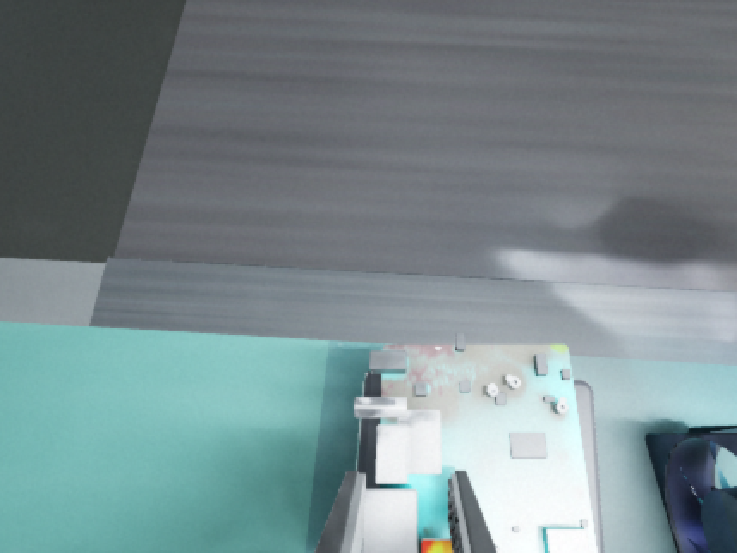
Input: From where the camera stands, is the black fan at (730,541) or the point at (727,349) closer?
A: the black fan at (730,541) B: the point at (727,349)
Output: A
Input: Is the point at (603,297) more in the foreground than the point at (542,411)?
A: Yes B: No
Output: B
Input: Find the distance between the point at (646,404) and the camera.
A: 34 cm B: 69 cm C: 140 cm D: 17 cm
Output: A
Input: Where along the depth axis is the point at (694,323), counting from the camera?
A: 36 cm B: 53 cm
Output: A
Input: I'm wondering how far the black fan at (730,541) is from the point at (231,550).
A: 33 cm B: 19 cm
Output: A
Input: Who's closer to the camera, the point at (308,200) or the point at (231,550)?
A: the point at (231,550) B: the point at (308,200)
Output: A
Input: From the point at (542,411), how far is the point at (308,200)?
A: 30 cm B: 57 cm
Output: A
